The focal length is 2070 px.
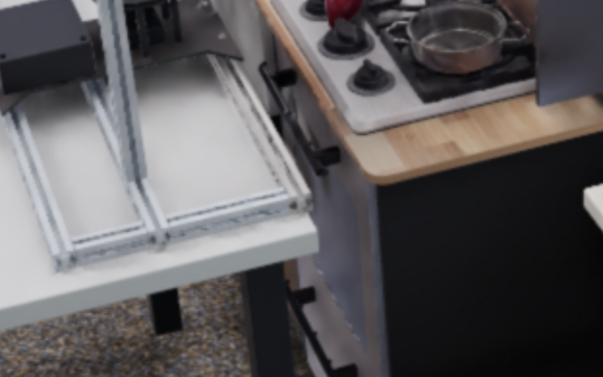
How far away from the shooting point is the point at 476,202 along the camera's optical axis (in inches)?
81.45

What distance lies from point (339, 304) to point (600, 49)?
0.451 metres

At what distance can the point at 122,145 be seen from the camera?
6.080 feet

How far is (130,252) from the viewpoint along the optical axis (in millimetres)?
1819

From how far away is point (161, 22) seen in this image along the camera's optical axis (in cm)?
203.0

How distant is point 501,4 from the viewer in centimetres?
219.7

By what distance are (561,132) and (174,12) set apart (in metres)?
0.392

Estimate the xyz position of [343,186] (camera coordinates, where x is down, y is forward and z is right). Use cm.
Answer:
(-0.2, 212.9, 4.3)

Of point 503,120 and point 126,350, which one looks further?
point 126,350

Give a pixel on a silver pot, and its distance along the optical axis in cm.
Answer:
[437, 35], 209.2 cm

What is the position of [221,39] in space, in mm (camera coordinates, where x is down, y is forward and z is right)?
(-146, 2029, -78)

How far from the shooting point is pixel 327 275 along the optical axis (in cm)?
230.4

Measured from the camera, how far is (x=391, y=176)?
1959 millimetres

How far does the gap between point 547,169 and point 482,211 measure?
3.09 inches

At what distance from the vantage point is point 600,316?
7.241 ft

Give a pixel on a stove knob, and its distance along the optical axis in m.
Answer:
(343, 35), 2.109 m

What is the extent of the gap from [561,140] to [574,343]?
0.307 m

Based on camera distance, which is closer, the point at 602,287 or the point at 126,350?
the point at 602,287
